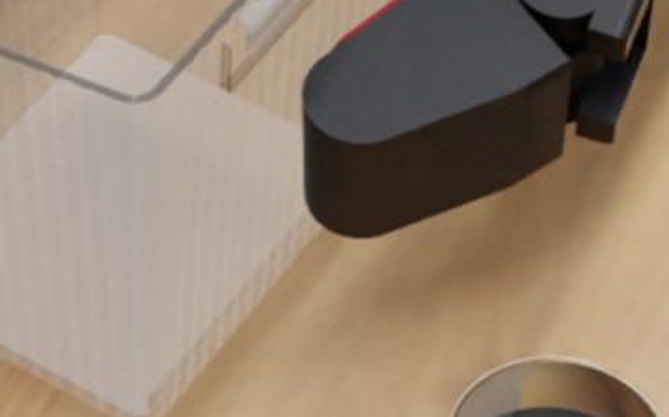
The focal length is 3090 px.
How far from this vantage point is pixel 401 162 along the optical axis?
0.657 m

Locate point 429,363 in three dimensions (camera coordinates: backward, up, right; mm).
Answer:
(-715, -36, 22)

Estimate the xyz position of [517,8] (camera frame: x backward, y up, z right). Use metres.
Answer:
(-0.664, 0.043, 0.039)

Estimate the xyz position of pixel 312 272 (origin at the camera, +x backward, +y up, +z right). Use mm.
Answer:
(-732, -15, -5)

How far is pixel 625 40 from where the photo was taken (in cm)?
65.9

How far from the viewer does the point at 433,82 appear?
25.75 inches

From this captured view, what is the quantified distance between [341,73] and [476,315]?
9.4cm

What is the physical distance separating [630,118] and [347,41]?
0.131m

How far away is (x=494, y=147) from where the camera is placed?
0.668 m

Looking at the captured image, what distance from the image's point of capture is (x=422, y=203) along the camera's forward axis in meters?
0.674

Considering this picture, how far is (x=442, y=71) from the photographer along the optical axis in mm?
656

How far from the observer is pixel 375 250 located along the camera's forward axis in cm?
73.8

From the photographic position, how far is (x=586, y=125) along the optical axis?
0.690 m

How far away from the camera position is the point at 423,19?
2.175 ft
